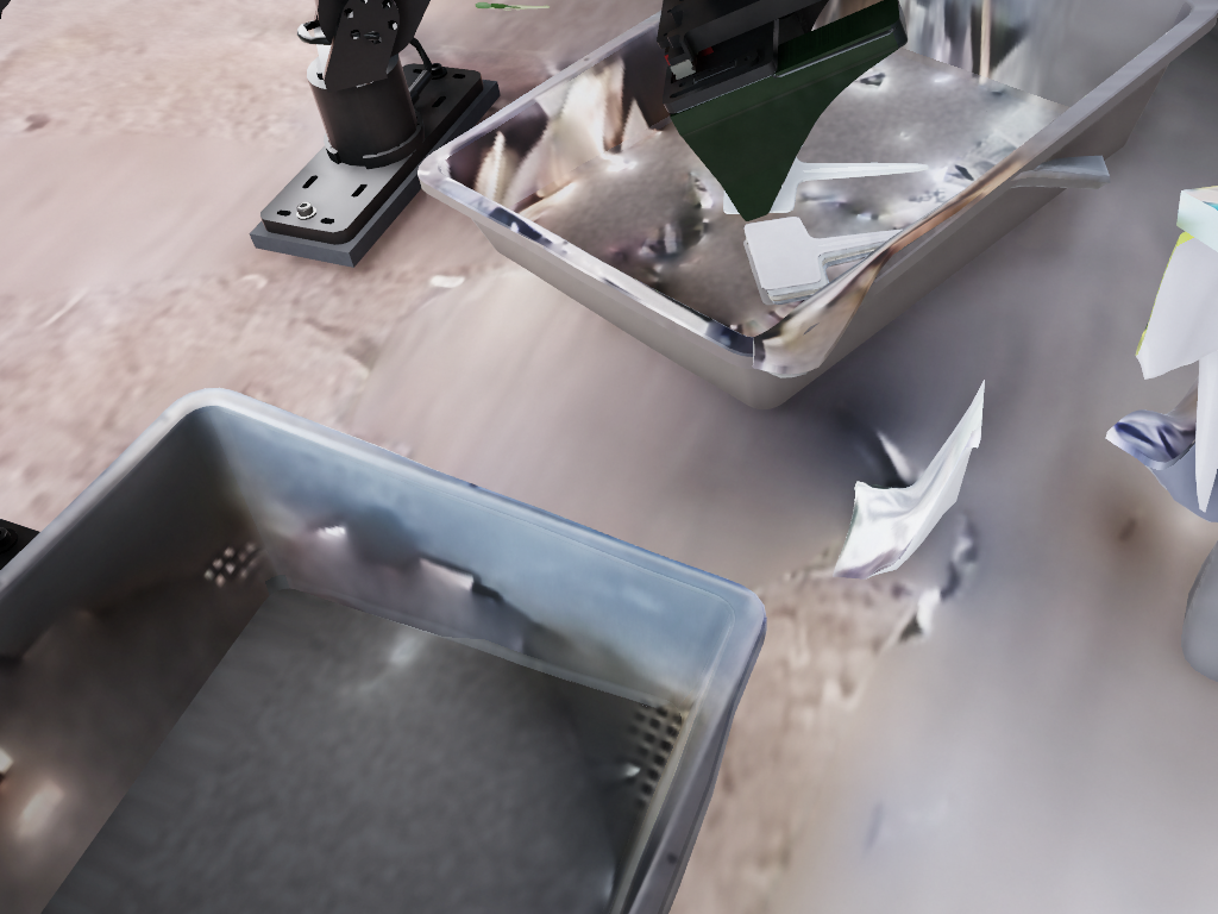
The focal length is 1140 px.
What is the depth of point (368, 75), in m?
0.722
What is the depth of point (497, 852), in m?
0.466
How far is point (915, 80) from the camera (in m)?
0.785
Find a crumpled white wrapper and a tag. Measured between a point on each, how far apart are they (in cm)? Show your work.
Crumpled white wrapper: pixel (880, 534), depth: about 53.8 cm
Tag: pixel (810, 170), depth: about 56.5 cm
Offset in the image plane: about 18.0 cm
Depth offset = 56.5 - 53.8 = 2.7 cm
Straight-line distance = sqrt(offset in the image plane^2 + depth offset^2) = sqrt(18.0^2 + 2.7^2) = 18.2 cm
